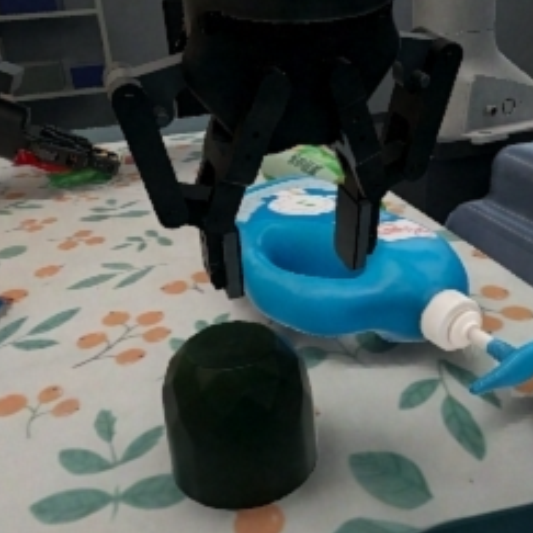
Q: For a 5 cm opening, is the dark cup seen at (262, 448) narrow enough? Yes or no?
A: No.
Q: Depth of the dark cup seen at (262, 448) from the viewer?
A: Around 27.2 cm.
